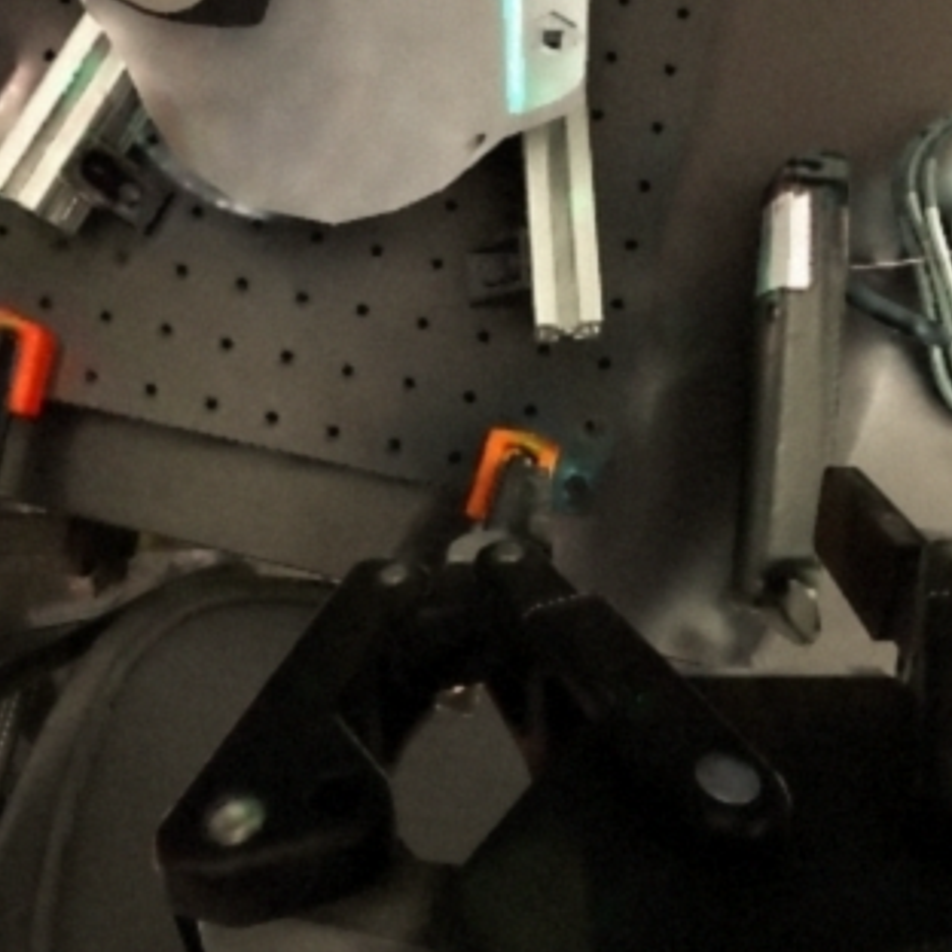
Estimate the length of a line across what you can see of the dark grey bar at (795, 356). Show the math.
Physical size ≈ 18.1 cm
Opposite edges: (773, 627), (812, 149)
Apparent size = √((812 - 773)² + (627 - 149)²) = 480 px
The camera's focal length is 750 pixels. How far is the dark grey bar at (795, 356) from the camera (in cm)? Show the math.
Depth = focal length · physical size / apparent size = 750 · 18.1 / 480 = 28.3 cm
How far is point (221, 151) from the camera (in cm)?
24.0
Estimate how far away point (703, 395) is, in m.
0.32
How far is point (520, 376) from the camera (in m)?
0.30
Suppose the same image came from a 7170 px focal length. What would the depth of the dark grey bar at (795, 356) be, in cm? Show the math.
Depth = focal length · physical size / apparent size = 7170 · 18.1 / 480 = 270.4 cm
